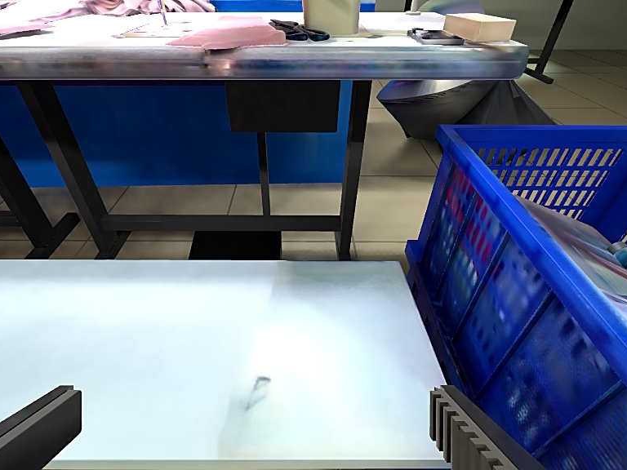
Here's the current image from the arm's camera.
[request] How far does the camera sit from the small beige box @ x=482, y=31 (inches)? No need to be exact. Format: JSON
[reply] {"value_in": 23}
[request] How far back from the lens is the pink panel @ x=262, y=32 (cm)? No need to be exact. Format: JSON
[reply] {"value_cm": 60}
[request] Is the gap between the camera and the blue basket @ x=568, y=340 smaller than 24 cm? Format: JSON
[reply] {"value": false}
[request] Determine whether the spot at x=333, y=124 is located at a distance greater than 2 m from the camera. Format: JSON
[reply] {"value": false}
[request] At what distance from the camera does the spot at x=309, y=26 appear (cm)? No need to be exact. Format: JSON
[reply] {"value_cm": 63}
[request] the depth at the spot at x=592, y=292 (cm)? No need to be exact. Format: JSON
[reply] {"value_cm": 33}
